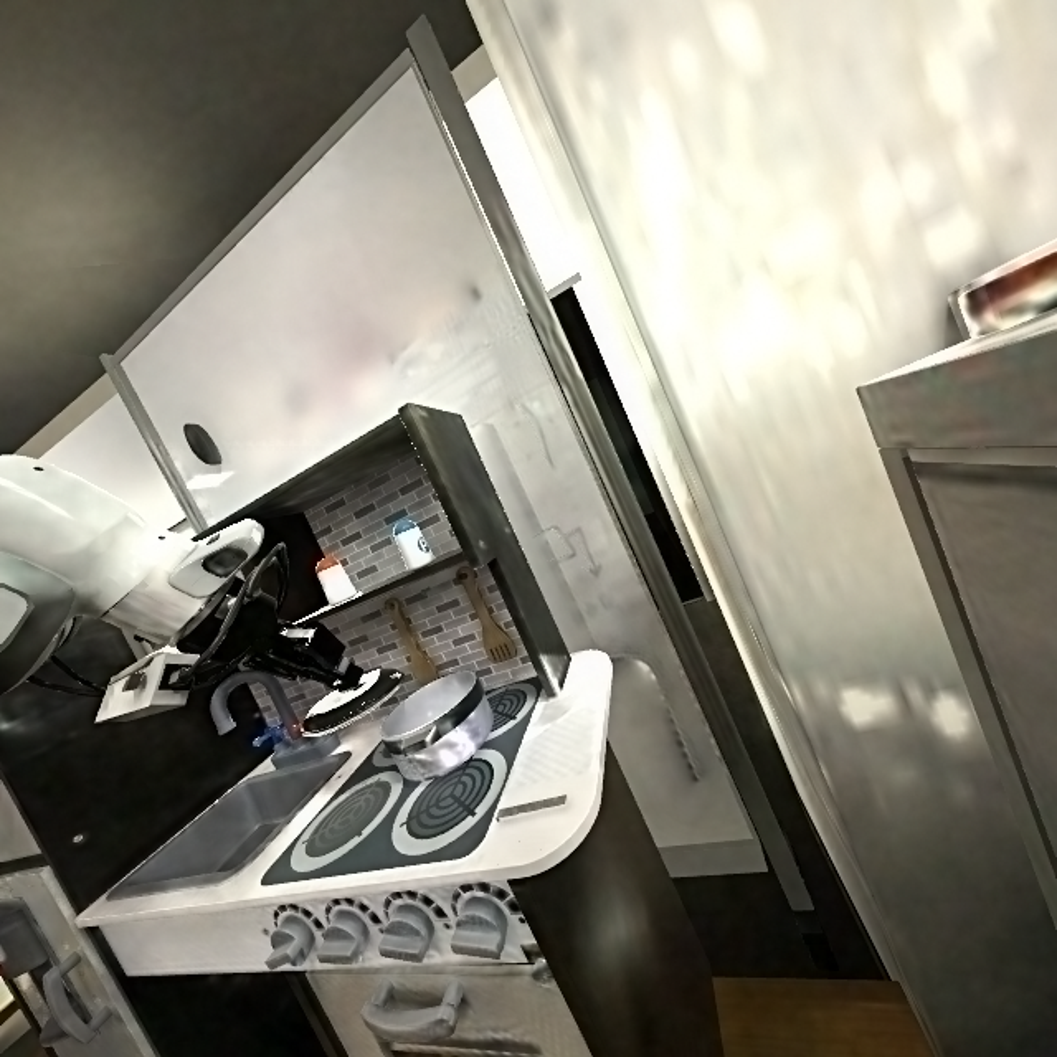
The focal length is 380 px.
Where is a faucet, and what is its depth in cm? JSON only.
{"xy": [273, 687], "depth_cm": 60.4}
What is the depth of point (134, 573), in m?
0.31
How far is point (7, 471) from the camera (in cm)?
27.3
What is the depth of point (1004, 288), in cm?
19.3
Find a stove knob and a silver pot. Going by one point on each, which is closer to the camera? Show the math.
Stove knob: at (410, 924), depth ≈ 30.8 cm
Silver pot: at (441, 709), depth ≈ 51.3 cm
Compare the depths: 30.8 < 51.3
Closer to the camera: stove knob
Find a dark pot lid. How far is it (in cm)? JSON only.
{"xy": [324, 719], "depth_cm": 41.3}
